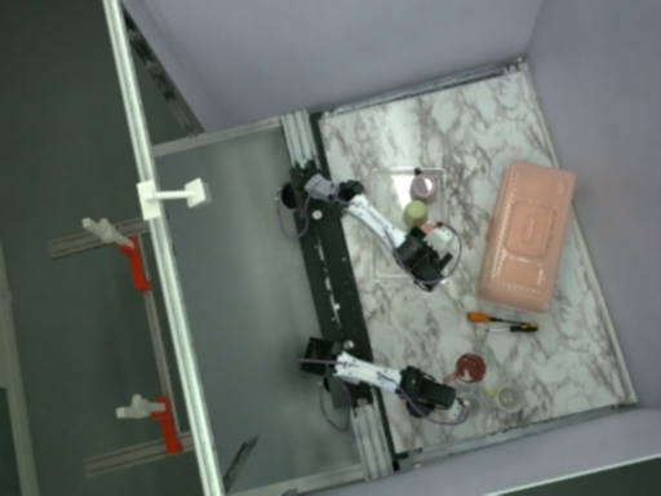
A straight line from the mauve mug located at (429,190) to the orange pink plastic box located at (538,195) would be thirty-four centimetres long.
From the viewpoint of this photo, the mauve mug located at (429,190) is two hundred twenty-eight centimetres away.
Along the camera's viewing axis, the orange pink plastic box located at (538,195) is two hundred eleven centimetres out.
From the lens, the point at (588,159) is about two hundred nine centimetres away.
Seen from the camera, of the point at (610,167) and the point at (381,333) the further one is the point at (381,333).
